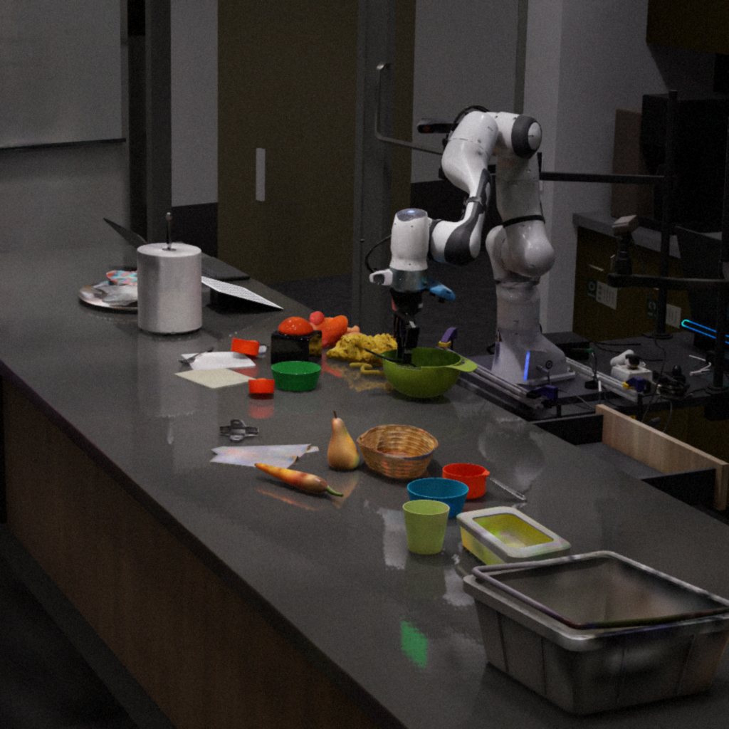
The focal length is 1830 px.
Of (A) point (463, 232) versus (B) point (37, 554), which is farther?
(B) point (37, 554)

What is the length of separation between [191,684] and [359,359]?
0.906 m

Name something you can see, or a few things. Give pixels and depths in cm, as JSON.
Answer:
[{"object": "white cylinder", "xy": [179, 272], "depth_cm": 480.1}, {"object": "paper", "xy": [228, 377], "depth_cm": 445.1}, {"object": "gray plastic bin", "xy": [630, 647], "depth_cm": 266.5}, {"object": "lime green mixing bowl", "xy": [432, 375], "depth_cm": 424.9}, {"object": "wicker basket", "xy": [395, 460], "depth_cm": 369.3}, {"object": "plate", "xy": [97, 295], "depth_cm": 528.8}]

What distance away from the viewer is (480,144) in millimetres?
4383

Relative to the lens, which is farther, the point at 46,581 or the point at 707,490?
the point at 46,581

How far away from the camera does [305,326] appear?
456.5cm

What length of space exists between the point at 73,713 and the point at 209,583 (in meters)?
0.669

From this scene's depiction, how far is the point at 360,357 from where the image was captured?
4593 mm

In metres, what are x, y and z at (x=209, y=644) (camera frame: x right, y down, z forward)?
(-0.369, 0.668, 4.366)

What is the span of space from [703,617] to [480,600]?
1.118ft

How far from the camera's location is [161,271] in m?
4.793

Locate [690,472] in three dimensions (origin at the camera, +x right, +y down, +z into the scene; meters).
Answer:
(0.713, 0.236, 4.008)

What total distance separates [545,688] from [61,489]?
2.939 metres

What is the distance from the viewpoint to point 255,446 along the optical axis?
3.901 metres

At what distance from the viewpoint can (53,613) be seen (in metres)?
5.357

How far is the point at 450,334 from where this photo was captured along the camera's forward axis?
5000 mm

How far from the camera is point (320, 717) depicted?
3793 mm

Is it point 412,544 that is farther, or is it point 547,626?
point 412,544
